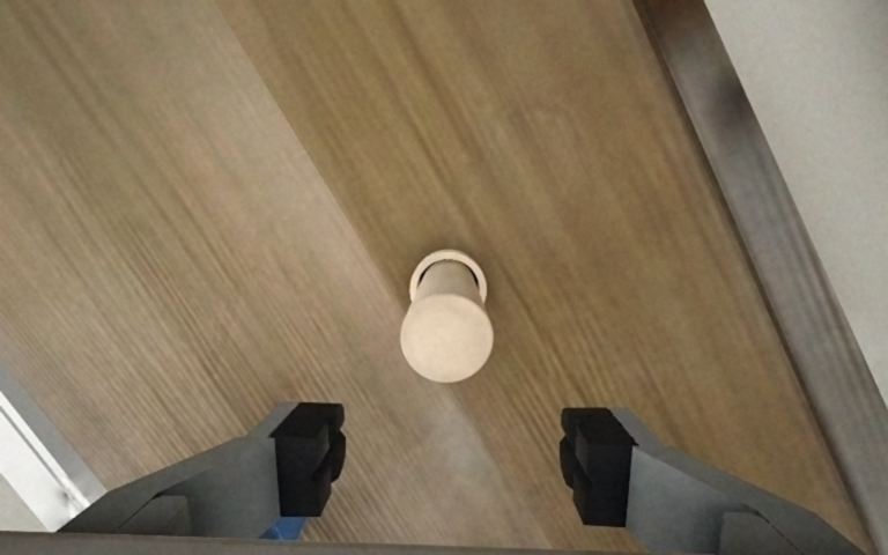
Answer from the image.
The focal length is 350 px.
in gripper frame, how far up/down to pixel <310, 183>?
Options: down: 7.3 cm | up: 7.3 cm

up: 7.3 cm

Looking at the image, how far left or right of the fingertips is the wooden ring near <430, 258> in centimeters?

left: 1.2 cm

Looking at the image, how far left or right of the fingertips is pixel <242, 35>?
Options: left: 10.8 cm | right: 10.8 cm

left: 10.8 cm

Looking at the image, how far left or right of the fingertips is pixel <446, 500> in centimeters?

left: 0.5 cm

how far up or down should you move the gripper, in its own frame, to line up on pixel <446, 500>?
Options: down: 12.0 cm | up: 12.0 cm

down: 12.0 cm

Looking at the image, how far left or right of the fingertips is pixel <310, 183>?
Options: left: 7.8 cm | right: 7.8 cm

left: 7.8 cm

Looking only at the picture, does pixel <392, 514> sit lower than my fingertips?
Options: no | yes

yes

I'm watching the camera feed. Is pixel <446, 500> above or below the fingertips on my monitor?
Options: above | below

below

